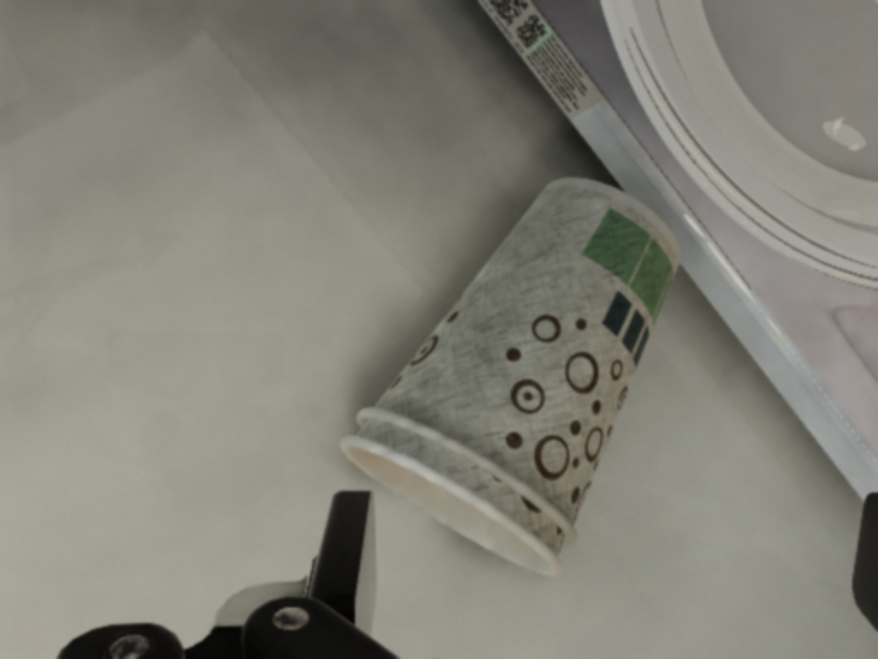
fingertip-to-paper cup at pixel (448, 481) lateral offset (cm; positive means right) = -2.7
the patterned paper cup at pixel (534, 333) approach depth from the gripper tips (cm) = 12.5
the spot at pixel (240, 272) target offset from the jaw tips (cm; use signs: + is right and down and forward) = [-10.3, -1.3, 17.2]
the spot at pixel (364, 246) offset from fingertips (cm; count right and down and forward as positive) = [-5.8, -2.0, 18.8]
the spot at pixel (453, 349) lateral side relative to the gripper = left
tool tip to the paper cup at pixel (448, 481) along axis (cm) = 9.2
